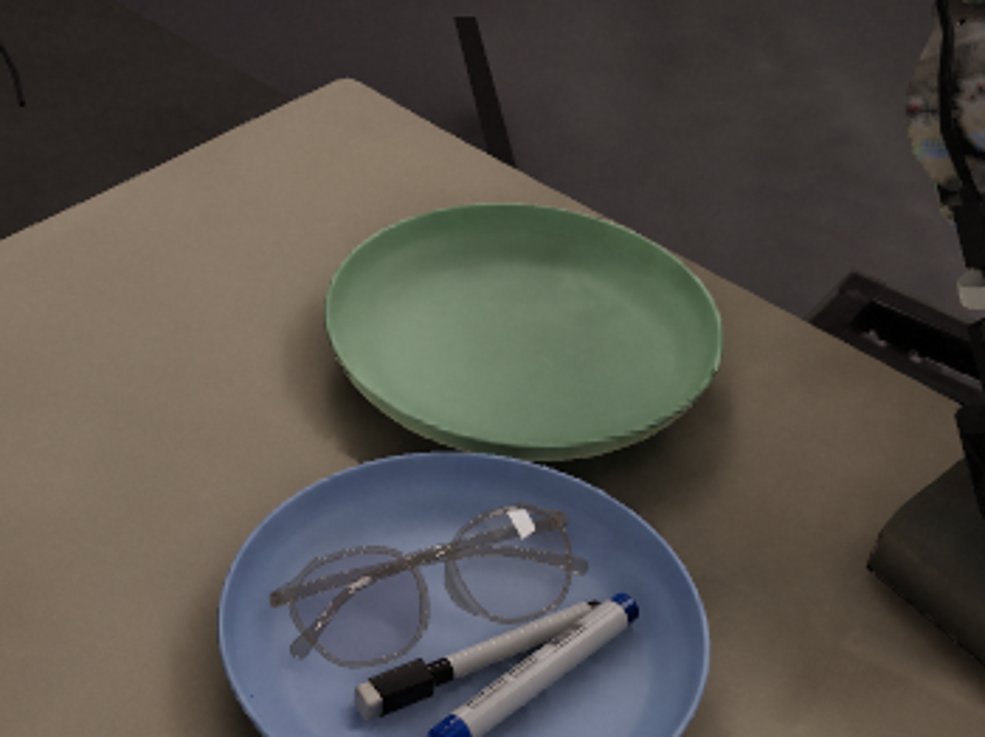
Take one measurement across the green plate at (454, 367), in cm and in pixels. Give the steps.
True size: about 19.1 cm
Edge pixels: (326, 331), (723, 331)
Apparent size = 723 - 326 = 397 px
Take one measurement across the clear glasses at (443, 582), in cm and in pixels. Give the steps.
True size: about 12.1 cm
Edge pixels: (295, 626), (570, 545)
Apparent size = sqrt((570 - 295)^2 + (626 - 545)^2) = 287 px
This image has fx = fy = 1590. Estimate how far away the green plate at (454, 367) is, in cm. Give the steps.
Depth = focal length * true size / apparent size = 1590 * 19.1 / 397 = 76.5 cm
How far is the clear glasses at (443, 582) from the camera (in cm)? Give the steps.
Depth = focal length * true size / apparent size = 1590 * 12.1 / 287 = 67.0 cm
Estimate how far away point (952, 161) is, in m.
0.59
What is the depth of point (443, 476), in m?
0.69
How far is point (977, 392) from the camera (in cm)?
180.7
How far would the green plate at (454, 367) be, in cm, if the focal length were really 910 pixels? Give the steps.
Depth = focal length * true size / apparent size = 910 * 19.1 / 397 = 43.8 cm
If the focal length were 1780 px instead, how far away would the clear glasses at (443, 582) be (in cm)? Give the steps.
Depth = focal length * true size / apparent size = 1780 * 12.1 / 287 = 75.0 cm
